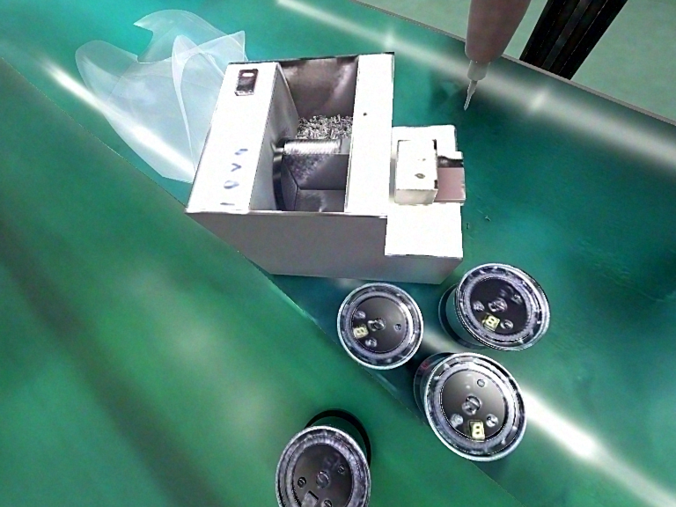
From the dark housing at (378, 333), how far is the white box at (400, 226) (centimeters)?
roughly 9.4 cm
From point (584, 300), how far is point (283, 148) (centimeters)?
roughly 33.0 cm
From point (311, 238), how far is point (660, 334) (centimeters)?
roughly 34.5 cm
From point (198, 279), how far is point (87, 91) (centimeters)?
roughly 45.1 cm
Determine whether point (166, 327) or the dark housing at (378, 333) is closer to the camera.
the dark housing at (378, 333)
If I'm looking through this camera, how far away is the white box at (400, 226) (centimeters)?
roughly 24.1 cm
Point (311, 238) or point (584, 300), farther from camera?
point (584, 300)
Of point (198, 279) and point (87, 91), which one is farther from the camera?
point (87, 91)
